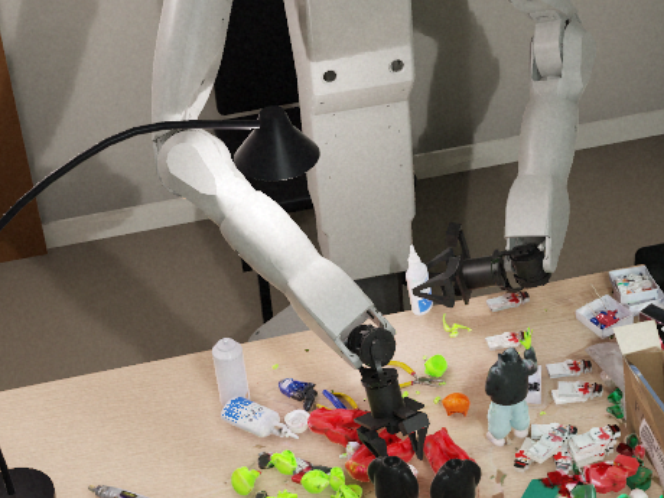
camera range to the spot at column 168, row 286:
4.59 meters
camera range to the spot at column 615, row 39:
4.80 meters
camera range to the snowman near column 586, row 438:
2.86 meters
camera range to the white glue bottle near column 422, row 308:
3.15 meters
